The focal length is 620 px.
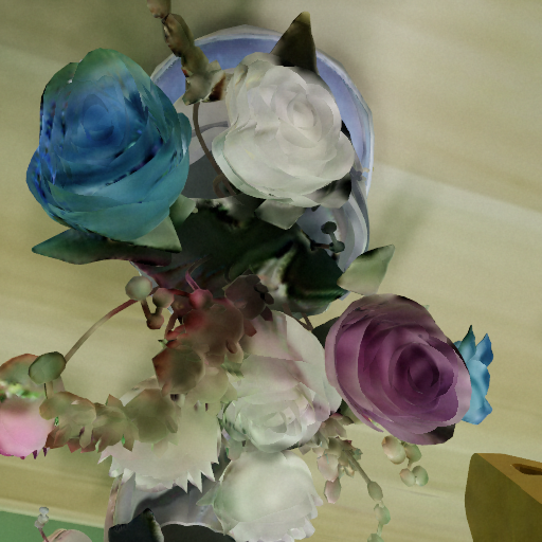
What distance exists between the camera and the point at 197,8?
0.26 m

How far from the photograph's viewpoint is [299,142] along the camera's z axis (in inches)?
5.94

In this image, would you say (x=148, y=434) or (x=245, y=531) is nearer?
(x=148, y=434)

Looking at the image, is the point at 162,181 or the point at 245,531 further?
the point at 245,531

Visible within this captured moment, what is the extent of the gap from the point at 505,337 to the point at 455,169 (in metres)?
0.12

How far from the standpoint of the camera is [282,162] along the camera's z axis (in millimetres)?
152

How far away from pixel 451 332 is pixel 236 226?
201mm

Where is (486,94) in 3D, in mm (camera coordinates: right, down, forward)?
(95, -78, 277)

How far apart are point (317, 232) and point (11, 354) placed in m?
0.23

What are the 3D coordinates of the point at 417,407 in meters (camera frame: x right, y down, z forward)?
(0.038, 0.035, 0.160)

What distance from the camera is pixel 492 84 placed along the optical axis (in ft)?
0.90

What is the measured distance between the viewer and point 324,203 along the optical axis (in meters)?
0.16

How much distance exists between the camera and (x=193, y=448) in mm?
163

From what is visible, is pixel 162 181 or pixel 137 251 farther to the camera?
pixel 137 251

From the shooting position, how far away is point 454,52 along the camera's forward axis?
26.6 centimetres

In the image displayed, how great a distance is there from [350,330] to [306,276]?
56mm

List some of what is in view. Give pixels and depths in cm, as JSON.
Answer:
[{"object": "blue rose", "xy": [78, 170], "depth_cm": 13.0}]

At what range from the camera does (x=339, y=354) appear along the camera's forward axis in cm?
16.3
